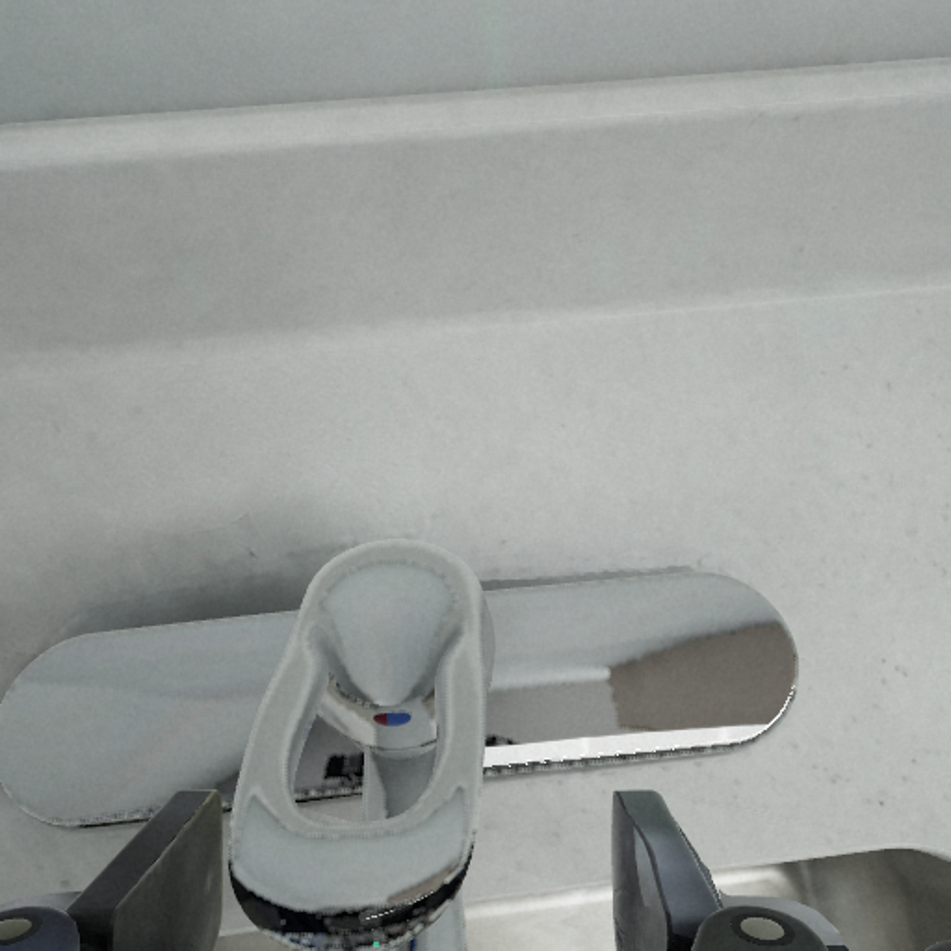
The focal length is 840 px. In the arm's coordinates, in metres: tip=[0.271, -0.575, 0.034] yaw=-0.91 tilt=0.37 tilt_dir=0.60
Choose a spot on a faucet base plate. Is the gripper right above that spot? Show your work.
Faucet base plate: at (573, 704)
Going straight down, the gripper lands at: (432, 833)
Error right in the image ~ 0.041 m
Error up in the image ~ 0.035 m
Image right, in the arm's axes = (cos(yaw), sin(yaw)) = (cos(-0.91), sin(-0.91)) = (0.614, -0.790)
Image up, in the arm's axes = (-sin(yaw), cos(yaw)) = (0.790, 0.614)
Move = error right * image right + error up * image up = 0.041 * (0.614, -0.790) + 0.035 * (0.790, 0.614) = (0.053, -0.011) m
New position = tip + move = (0.271, -0.575) + (0.053, -0.011) = (0.324, -0.586) m
Length of the move = sqrt(0.053**2 + (-0.011)**2) = 0.054 m
Lined up (within 0.02 m)? 0.054 >= 0.02, so no
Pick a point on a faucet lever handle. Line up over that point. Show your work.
Faucet lever handle: at (381, 688)
Going straight down, the gripper lands at: (432, 833)
Error right in the image ~ -0.009 m
Error up in the image ~ 0.029 m
Image right, in the arm's axes = (cos(yaw), sin(yaw)) = (cos(-0.91), sin(-0.91)) = (0.614, -0.790)
Image up, in the arm's axes = (-sin(yaw), cos(yaw)) = (0.790, 0.614)
Move = error right * image right + error up * image up = -0.009 * (0.614, -0.790) + 0.029 * (0.790, 0.614) = (0.017, 0.025) m
New position = tip + move = (0.271, -0.575) + (0.017, 0.025) = (0.288, -0.550) m
Length of the move = sqrt(0.017**2 + 0.025**2) = 0.030 m
Lined up to begin with (within 0.02 m)? 0.030 >= 0.02, so no
